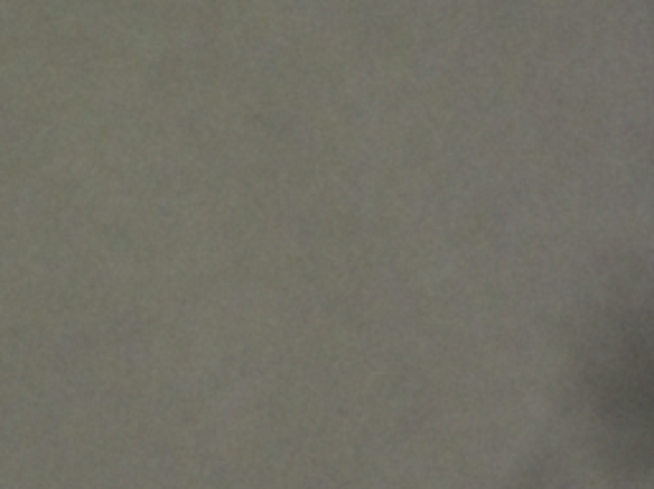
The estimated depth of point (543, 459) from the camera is 11 in.
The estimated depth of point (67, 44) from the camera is 12 in.
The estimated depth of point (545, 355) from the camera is 11 in.
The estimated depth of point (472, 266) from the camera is 11 in.
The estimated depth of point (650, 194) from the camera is 11 in.
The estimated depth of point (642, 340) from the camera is 11 in.
